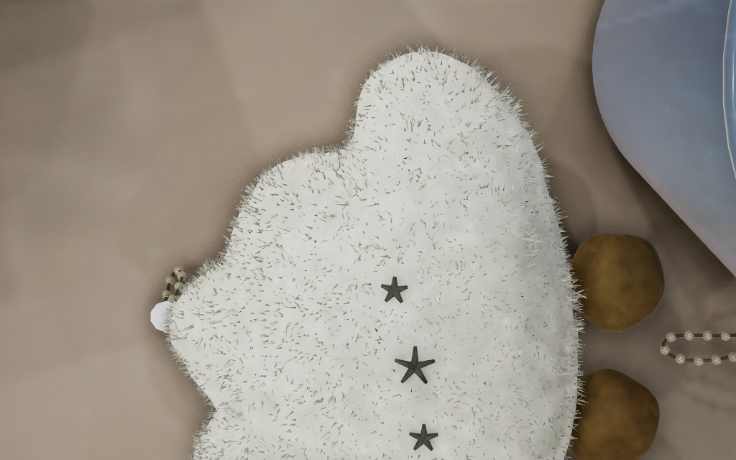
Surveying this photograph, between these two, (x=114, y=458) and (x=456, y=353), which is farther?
(x=114, y=458)

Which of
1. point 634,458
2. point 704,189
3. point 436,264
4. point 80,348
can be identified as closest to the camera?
point 704,189

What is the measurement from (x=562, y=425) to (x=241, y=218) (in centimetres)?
7.1

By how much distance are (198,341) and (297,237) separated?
0.095 feet

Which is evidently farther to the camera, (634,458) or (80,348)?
(80,348)

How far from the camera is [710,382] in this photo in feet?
0.643

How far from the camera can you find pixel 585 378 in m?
0.175

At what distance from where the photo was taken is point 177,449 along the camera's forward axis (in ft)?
0.654

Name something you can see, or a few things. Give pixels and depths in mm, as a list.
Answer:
- white plush [429,228]: 152 mm

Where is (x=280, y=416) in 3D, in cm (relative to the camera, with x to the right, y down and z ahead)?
(-1.6, 3.3, 15.8)

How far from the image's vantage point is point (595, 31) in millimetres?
175

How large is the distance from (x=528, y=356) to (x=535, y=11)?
0.240 feet

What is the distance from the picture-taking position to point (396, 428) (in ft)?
0.506

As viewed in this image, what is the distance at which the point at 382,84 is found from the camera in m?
0.159

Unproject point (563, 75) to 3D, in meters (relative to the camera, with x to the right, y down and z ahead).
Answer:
(0.041, -0.032, 0.185)

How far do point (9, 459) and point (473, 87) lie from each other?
0.438 ft

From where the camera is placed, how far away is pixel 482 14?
0.599 feet

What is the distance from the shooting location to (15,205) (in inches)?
7.48
